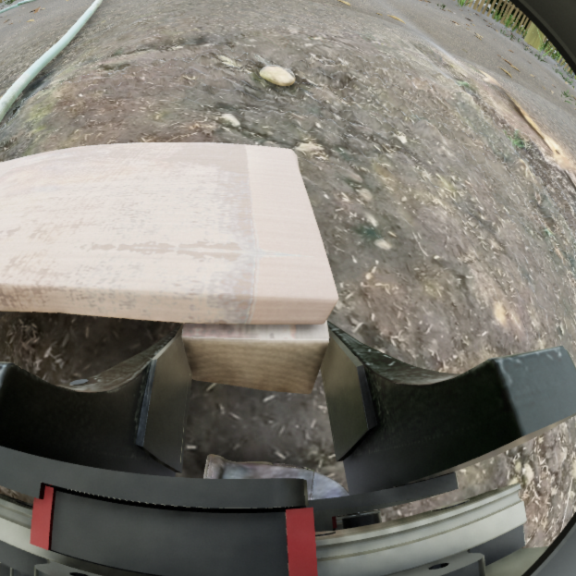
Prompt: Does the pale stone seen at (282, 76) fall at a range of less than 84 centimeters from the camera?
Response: yes

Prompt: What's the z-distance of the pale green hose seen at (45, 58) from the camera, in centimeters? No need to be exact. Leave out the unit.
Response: 38

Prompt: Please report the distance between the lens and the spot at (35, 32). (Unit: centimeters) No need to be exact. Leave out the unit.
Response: 54

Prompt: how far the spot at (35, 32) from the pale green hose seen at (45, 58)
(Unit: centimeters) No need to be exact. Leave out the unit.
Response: 52

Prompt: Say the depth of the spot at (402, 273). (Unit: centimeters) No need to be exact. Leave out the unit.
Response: 28

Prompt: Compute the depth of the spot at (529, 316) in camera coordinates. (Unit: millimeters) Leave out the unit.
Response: 292

